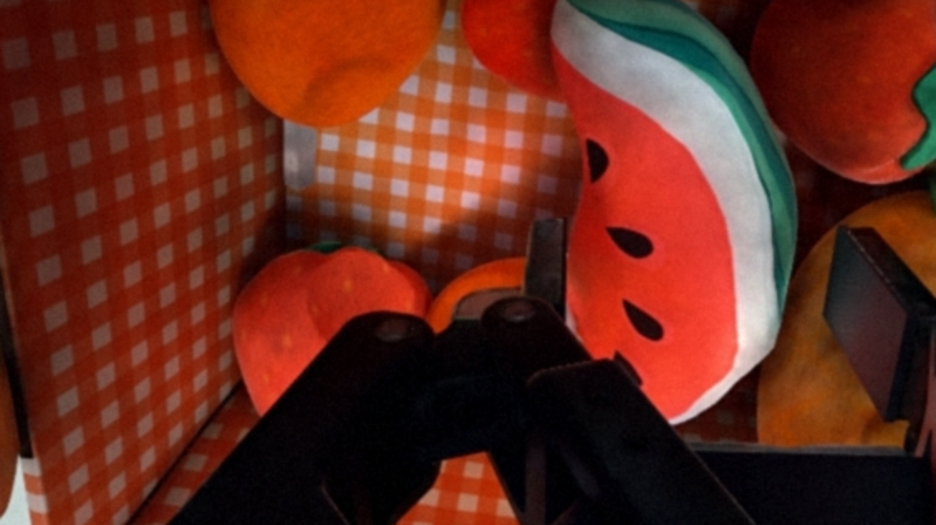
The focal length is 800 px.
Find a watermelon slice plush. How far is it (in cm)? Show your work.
Location: (681, 269)
Endpoints: (578, 205), (795, 191)
Apparent span = sqrt((795 - 578)**2 + (205 - 191)**2) = 217 px
True span ~ 5.0 cm
Depth = focal length * true span / apparent span = 800 * 5.0 / 217 = 18.4 cm
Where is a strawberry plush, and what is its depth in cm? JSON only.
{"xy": [844, 55], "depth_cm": 16.8}
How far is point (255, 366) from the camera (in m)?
0.206
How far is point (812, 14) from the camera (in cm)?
17.8
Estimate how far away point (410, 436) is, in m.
0.118
